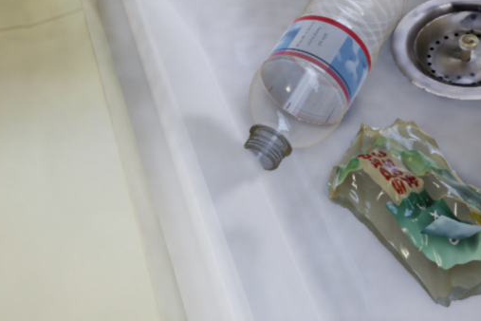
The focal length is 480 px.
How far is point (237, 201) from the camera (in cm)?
21.9
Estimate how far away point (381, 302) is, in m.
0.287
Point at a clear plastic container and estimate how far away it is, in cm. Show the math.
Pixel: (326, 84)
Opposite edges: (279, 40), (359, 88)
Apparent span = sqrt((359 - 279)^2 + (88 - 40)^2) = 93 px
True span: about 6.5 cm
Depth = focal length * true span / apparent span = 480 * 6.5 / 93 = 33.5 cm
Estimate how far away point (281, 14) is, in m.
0.428
